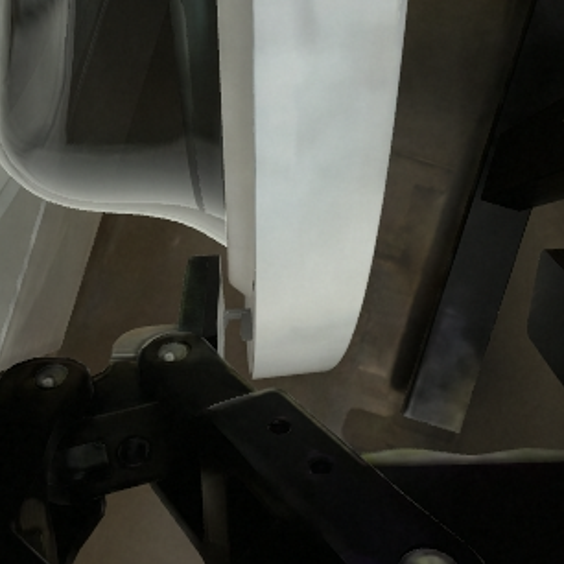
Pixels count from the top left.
If the hand keeps moving straight where it points, how far until the fingertips are level with point (306, 56)?
Answer: Around 4.6 cm forward.
Sideways, where's point (306, 56) compared to the fingertips?
Answer: About 1.2 cm left.
Horizontal and vertical move so the jaws point at point (235, 58)?
Answer: The move is 3.0 cm left and 3.6 cm up.
vertical gripper-frame offset to point (306, 56)?
Answer: 4.0 cm up in the wrist view.
